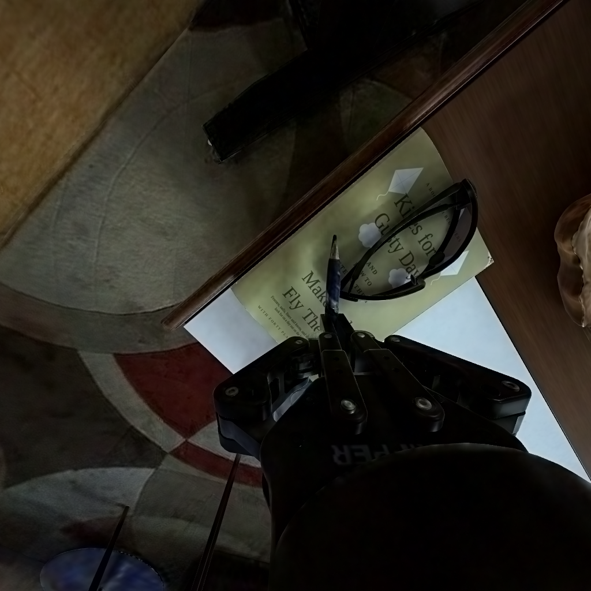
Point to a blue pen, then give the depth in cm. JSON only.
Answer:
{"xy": [330, 276], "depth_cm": 14.9}

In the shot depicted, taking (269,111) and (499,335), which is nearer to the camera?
(499,335)

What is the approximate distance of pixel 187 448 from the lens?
0.797 meters

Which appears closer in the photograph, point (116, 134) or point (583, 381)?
point (583, 381)

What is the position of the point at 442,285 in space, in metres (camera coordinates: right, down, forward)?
(0.139, -0.009, 0.193)

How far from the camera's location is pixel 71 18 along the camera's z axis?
18.48 inches

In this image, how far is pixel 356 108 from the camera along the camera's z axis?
0.523 metres

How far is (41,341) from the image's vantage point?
0.662 meters

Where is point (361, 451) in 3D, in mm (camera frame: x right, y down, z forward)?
(20, 46, 60)

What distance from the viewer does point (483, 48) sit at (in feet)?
0.538

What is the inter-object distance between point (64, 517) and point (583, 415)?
5.610 ft

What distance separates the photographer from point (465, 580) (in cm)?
2.3

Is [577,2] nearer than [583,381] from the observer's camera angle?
Yes

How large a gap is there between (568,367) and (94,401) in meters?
1.200

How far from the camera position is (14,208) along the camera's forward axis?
1.871 feet

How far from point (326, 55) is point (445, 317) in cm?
47.5

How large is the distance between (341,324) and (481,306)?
207 millimetres

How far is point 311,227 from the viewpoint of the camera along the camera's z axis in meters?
0.178
